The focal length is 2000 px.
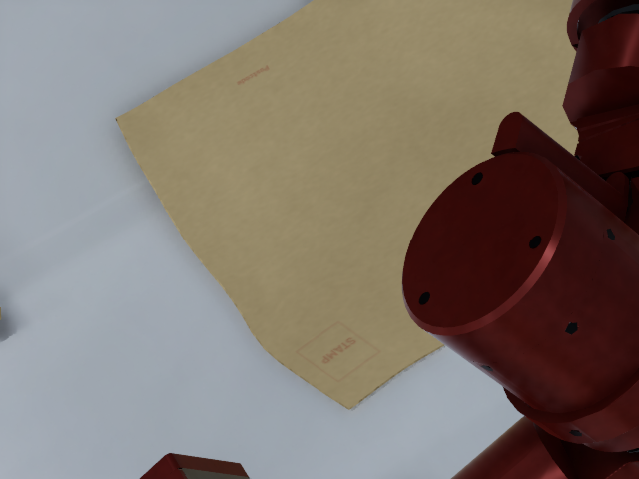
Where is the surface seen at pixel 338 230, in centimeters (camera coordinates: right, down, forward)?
(0.8, -0.4, 78.6)

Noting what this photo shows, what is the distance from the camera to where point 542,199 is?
49.8 centimetres

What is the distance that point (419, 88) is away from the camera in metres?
0.816

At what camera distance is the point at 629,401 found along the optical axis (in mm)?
512

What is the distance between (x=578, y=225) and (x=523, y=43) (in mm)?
337

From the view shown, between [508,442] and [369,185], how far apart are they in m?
0.250

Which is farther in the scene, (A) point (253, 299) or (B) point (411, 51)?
(B) point (411, 51)

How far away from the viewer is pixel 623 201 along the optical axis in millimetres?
544

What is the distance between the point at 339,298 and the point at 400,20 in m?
0.130

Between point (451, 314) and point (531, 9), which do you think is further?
point (531, 9)

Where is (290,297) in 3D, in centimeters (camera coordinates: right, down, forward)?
(-1.1, 2.3, 77.2)

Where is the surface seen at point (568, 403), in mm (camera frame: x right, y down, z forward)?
(64, 42, 516)

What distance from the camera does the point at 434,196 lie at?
2.595ft

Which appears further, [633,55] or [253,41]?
[253,41]

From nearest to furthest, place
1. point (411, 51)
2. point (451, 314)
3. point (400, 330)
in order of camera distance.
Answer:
point (451, 314), point (400, 330), point (411, 51)

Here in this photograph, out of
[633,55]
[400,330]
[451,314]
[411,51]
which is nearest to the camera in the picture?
[451,314]

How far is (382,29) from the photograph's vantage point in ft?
2.716

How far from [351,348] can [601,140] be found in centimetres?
21.9

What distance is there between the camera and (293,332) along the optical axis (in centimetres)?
76.5

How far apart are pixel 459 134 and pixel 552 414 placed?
29.4 centimetres

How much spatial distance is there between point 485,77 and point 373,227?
0.083m

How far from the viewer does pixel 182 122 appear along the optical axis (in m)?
0.810

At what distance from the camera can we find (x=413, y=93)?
815mm
